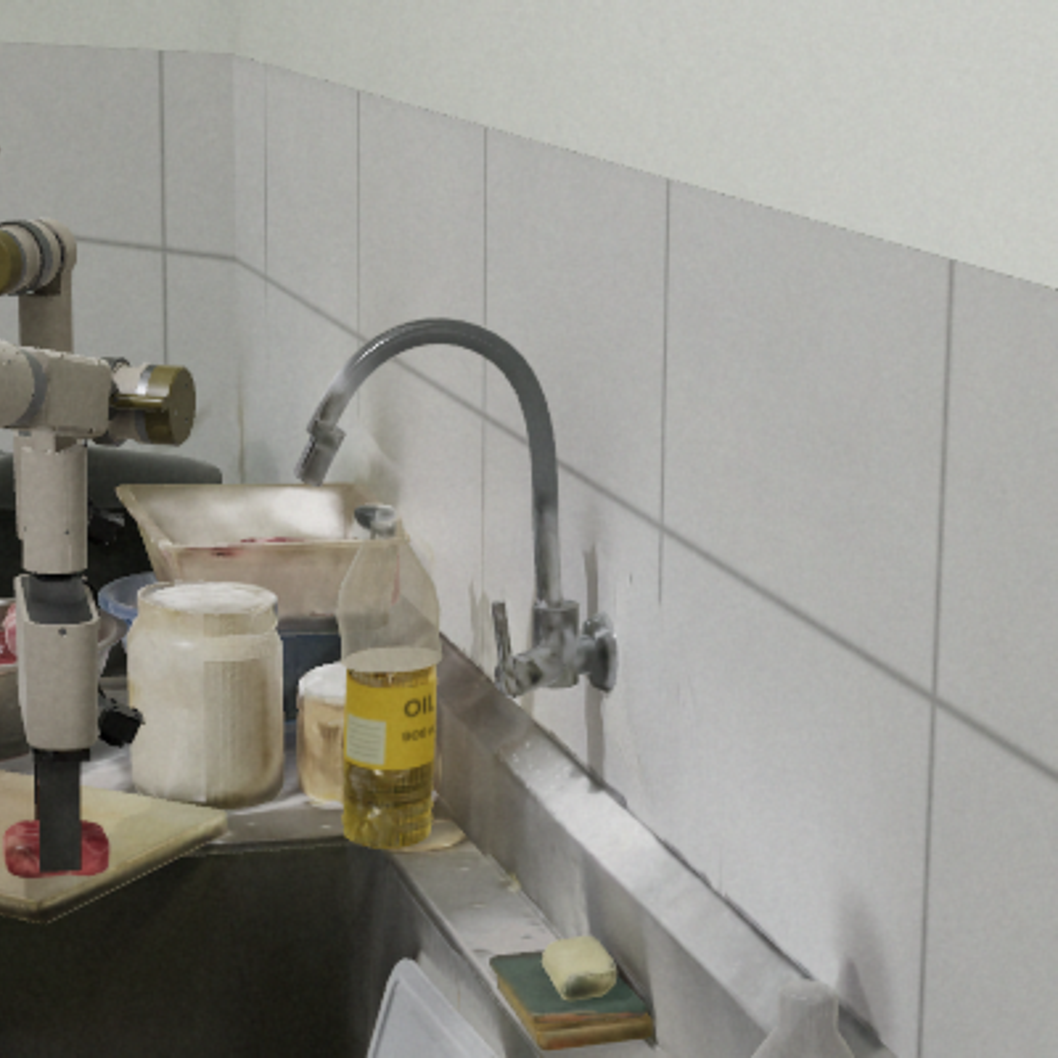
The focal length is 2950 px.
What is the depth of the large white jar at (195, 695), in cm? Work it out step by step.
Actual size ≈ 11.4 cm
Edges: (129, 697), (282, 694)
Size in the image = √((282 − 129)² + (697 − 694)²) = 153 px
Depth = focal length × actual size ÷ size in the image = 2950 × 11.4 ÷ 153 = 219.8 cm
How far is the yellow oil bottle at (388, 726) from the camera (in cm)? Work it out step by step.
Actual size ≈ 23.4 cm
Edges: (388, 521), (388, 849)
Size in the image = 849 − 521 = 328 px
Depth = focal length × actual size ÷ size in the image = 2950 × 23.4 ÷ 328 = 210.5 cm
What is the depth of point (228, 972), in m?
2.15
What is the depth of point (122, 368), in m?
1.88
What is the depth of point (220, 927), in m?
2.15
